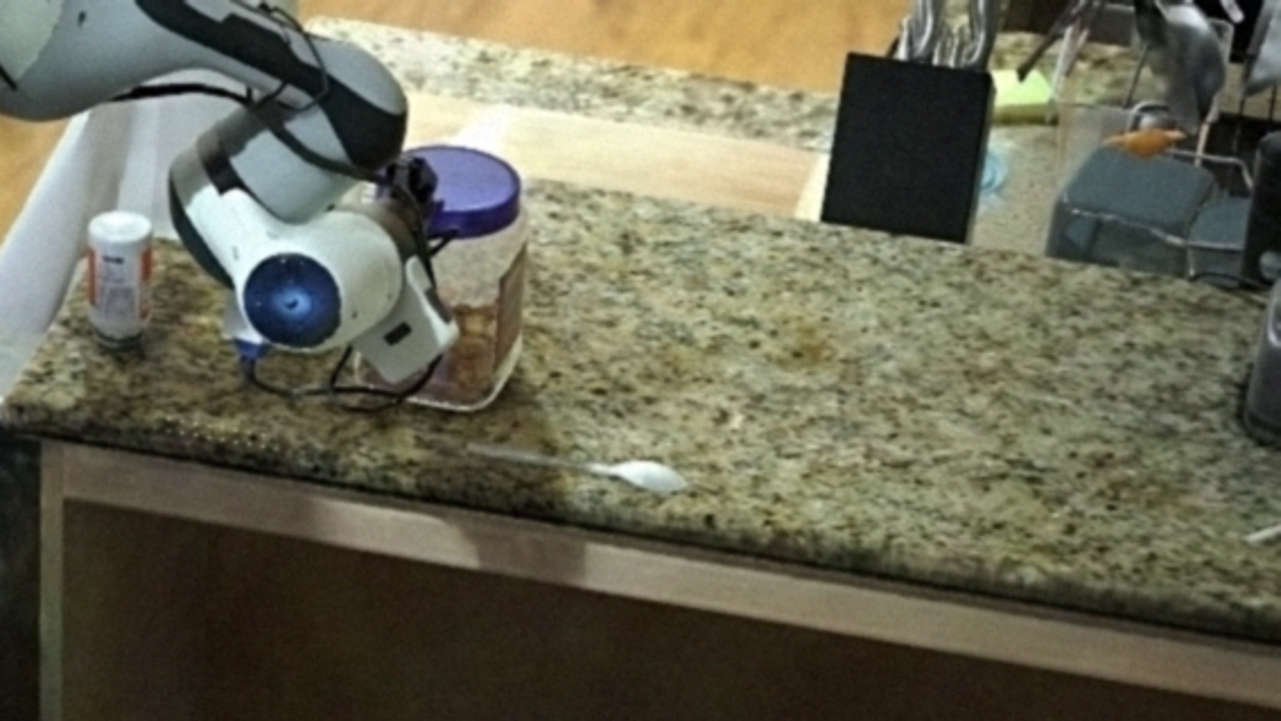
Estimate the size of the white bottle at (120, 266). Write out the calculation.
Physical size: about 9.9 cm
Opposite edges: (120, 212), (120, 338)
Apparent size = 338 - 212 = 126 px
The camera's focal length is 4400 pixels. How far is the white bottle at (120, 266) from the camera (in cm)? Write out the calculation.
Distance = focal length * physical size / apparent size = 4400 * 9.9 / 126 = 345.7 cm
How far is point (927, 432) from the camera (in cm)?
347.0
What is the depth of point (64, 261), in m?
3.604
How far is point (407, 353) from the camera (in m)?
3.176
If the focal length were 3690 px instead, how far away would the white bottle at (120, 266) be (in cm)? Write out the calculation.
Distance = focal length * physical size / apparent size = 3690 * 9.9 / 126 = 289.9 cm
